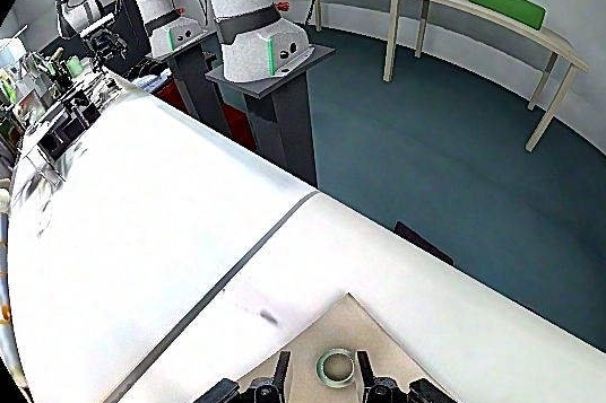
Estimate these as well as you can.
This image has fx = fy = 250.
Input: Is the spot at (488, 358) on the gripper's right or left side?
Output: right
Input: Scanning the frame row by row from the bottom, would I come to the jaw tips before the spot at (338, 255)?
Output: yes
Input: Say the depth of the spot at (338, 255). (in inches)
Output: around 9.5 inches
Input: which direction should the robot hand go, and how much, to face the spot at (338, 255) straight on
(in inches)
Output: right 0.6 inches / up 2.0 inches
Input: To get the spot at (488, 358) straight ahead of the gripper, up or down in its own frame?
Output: down
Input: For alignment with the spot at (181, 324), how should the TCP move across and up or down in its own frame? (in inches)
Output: left 5.8 inches / down 1.0 inches
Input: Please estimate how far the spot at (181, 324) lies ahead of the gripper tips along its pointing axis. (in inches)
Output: around 2.7 inches
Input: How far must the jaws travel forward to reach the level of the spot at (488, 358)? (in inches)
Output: around 1.2 inches
